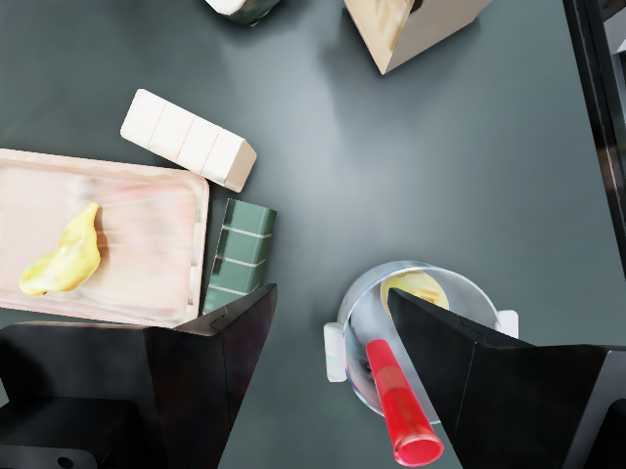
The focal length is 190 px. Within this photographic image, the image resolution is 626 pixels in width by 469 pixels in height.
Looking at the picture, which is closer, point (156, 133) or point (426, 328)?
point (426, 328)

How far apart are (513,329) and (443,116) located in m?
0.19

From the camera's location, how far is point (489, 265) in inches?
7.43

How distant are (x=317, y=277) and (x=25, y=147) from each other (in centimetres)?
31.0

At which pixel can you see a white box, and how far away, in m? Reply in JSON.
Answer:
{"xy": [215, 149], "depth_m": 0.148}

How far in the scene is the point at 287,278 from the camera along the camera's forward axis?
190 mm

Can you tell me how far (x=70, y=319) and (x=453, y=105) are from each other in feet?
1.42

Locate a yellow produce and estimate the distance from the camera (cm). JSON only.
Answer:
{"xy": [38, 279], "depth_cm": 15.2}

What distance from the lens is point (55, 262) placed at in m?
0.16

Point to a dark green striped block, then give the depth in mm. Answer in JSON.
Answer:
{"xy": [244, 226], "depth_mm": 151}

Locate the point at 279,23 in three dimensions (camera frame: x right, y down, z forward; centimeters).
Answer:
(-3.2, -19.7, 17.9)

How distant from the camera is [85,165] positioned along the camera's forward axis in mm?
175

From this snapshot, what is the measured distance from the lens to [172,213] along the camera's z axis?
0.19 meters

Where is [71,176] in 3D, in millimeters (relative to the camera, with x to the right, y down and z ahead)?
(-233, -56, 185)

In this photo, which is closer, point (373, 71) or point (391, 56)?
point (391, 56)

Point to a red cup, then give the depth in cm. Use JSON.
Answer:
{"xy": [414, 429], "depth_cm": 11.2}

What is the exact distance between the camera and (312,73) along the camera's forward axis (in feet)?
0.59

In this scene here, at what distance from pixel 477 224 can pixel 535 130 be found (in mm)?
103

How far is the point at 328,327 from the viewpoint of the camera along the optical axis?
0.454ft

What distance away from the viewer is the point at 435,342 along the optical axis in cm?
6.6

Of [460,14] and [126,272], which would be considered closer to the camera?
[460,14]
